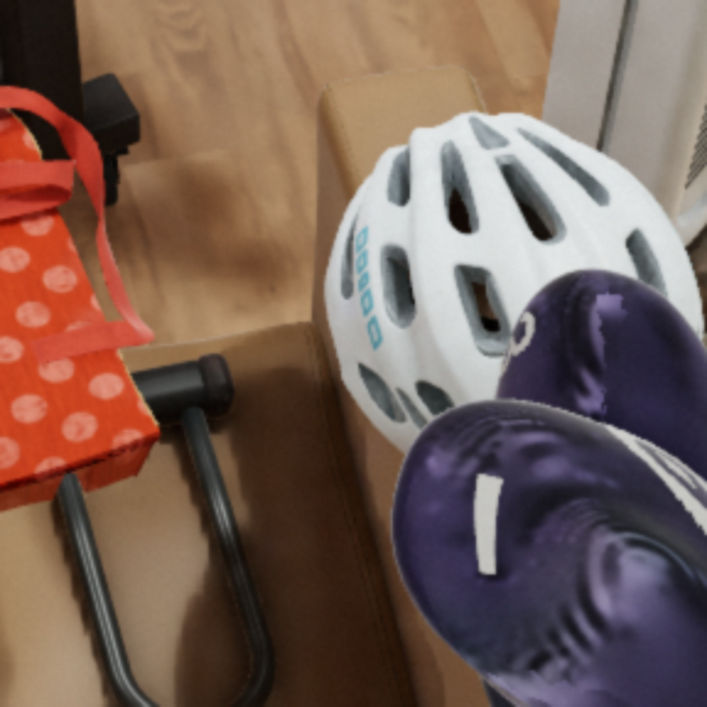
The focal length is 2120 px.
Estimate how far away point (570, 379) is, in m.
0.825
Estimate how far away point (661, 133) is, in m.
1.578
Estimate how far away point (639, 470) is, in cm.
76.7
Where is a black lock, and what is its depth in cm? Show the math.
Position in the image: (180, 386)
Opposite edges: (177, 363), (272, 688)
Apparent span = sqrt((272 - 177)**2 + (688 - 363)**2) = 339 px
Physical span ~ 24.5 cm
Depth = focal length * physical span / apparent span = 2120 * 24.5 / 339 = 153.2 cm
